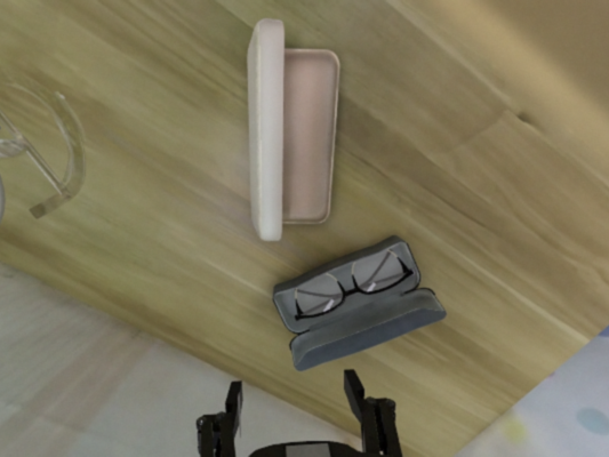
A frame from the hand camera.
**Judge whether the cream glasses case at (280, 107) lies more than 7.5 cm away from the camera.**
yes

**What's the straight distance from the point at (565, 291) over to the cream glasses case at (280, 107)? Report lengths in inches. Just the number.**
16.1

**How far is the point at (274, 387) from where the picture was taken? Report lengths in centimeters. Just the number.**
36.4

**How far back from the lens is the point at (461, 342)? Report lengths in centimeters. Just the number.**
35.9

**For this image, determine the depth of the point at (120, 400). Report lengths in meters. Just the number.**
0.252

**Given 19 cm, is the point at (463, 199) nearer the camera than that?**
no

